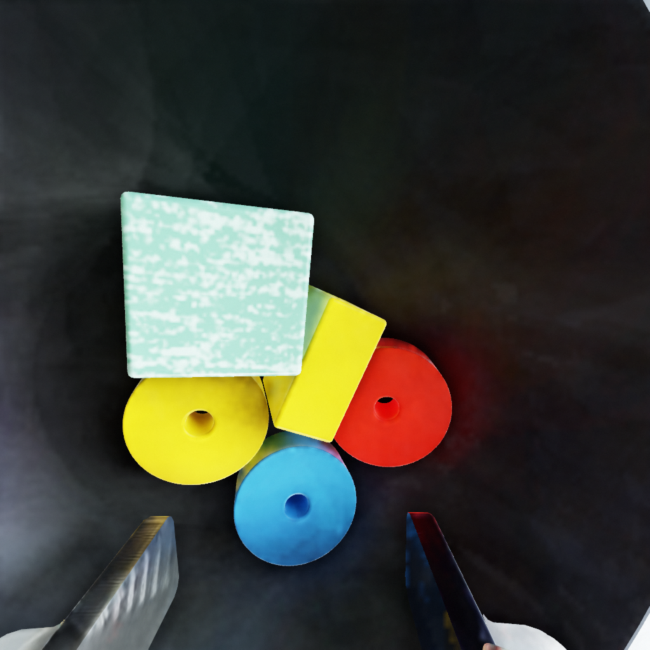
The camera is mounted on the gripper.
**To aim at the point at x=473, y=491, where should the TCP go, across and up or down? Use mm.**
51mm right; 7mm up.

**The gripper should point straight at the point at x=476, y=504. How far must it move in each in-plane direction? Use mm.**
52mm right; 5mm up.

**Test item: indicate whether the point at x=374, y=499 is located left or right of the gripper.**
Right.

